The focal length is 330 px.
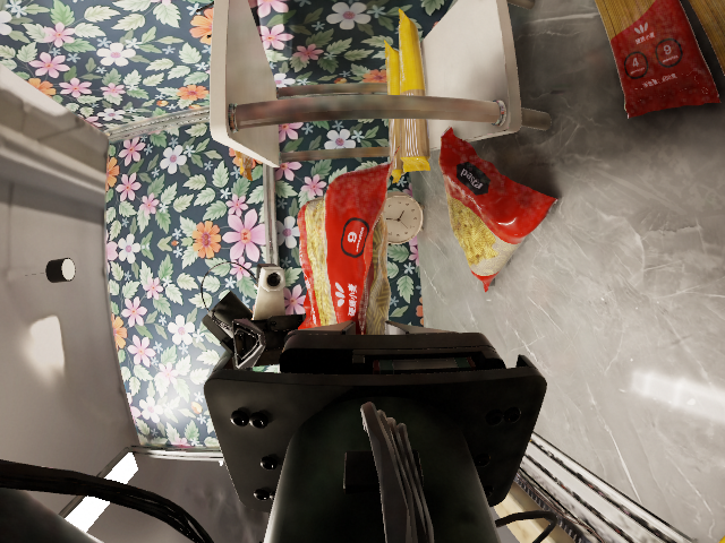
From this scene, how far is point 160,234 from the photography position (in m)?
0.836

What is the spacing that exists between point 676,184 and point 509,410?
0.236m

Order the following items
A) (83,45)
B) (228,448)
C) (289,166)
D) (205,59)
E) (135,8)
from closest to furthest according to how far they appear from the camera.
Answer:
(228,448) < (135,8) < (83,45) < (205,59) < (289,166)

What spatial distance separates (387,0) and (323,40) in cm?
18.0

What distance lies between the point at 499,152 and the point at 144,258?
94.6 cm

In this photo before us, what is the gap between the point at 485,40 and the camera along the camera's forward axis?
288 mm

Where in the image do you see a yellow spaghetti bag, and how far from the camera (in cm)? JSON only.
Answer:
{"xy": [409, 46], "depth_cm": 45.0}

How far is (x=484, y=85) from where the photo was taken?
315 millimetres

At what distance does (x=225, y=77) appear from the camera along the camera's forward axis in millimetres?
239

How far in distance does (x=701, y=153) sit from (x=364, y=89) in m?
0.689

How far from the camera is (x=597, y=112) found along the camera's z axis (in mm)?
231

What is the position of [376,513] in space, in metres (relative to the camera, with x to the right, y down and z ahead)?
(0.002, 0.042, 0.047)

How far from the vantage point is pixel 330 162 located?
2.956 ft

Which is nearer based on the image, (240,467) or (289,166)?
(240,467)

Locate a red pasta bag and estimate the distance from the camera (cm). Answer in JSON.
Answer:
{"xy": [354, 268], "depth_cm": 18.4}

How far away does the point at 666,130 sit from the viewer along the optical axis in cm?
16.1

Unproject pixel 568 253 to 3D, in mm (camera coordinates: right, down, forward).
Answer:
(223, -19, 310)

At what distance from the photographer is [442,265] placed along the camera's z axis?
27.27 inches

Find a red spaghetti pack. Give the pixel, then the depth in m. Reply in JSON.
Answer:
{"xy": [644, 48], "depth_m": 0.140}

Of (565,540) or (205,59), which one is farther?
(205,59)
